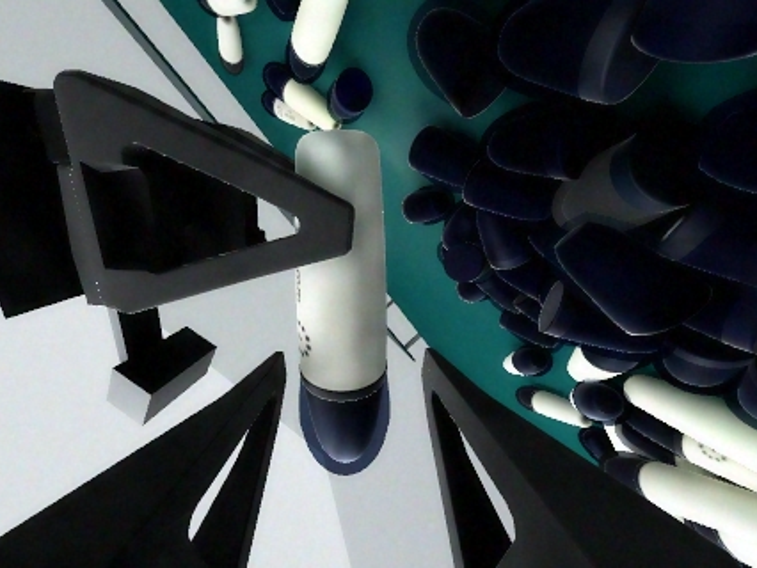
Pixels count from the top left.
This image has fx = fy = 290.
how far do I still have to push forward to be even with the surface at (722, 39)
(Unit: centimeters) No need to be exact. 2 centimeters.
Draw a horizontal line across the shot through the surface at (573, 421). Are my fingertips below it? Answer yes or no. No.
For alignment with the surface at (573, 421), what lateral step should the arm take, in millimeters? 300 millimeters right.
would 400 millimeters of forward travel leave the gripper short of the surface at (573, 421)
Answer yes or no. No.
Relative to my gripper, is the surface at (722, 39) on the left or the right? Right.
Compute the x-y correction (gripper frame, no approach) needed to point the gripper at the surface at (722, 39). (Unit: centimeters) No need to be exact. 10 centimeters right and 10 centimeters up.
